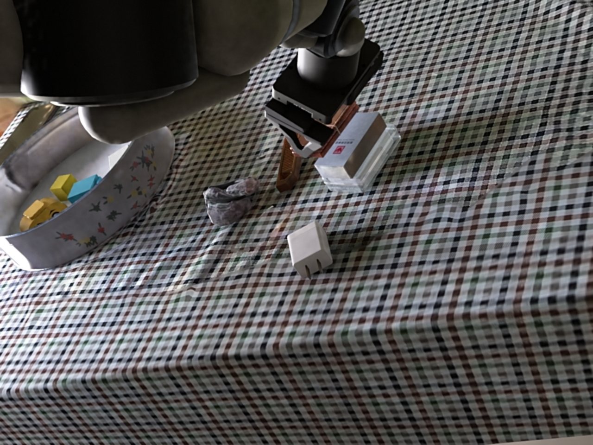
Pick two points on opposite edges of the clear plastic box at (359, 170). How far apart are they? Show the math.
Real span ≈ 9.1 cm
Opposite edges: (335, 191), (400, 137)
Apparent span = √((400 − 335)² + (191 − 137)²) = 85 px
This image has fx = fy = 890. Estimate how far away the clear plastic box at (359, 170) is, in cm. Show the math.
Distance = focal length × real span ÷ apparent span = 890 × 9.1 ÷ 85 = 95.3 cm
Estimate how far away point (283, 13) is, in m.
0.49
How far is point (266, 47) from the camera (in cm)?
47.9
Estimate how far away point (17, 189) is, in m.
1.30
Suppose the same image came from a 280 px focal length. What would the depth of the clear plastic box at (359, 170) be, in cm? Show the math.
Distance = focal length × real span ÷ apparent span = 280 × 9.1 ÷ 85 = 30.0 cm
